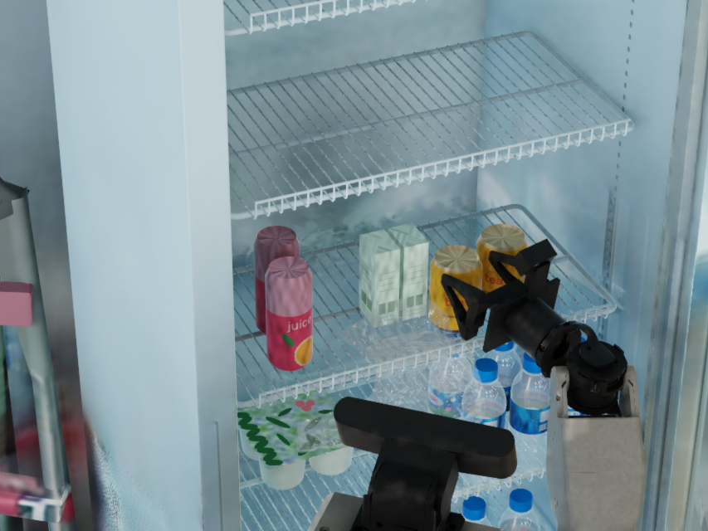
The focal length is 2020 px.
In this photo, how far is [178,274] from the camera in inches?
84.26

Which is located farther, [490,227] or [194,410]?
[490,227]

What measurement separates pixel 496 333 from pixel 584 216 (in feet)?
0.908

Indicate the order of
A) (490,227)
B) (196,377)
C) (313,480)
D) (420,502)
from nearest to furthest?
(420,502), (196,377), (490,227), (313,480)

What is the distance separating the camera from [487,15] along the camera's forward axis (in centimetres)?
263.6

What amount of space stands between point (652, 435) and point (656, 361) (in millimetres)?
107

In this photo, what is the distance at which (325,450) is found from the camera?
2.499 m

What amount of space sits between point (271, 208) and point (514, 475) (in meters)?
0.548

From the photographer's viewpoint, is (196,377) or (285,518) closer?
(196,377)

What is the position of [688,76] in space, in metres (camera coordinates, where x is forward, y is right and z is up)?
(2.190, 0.364, 0.205)

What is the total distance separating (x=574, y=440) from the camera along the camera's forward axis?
220.2 centimetres

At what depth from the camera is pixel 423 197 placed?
2762mm

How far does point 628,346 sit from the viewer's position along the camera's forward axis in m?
2.472

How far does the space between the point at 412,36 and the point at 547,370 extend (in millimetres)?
549

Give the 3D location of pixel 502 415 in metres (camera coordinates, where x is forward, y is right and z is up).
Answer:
(2.460, 0.181, -0.183)

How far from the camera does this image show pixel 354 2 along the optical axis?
2549 mm

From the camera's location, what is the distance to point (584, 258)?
2.531 m
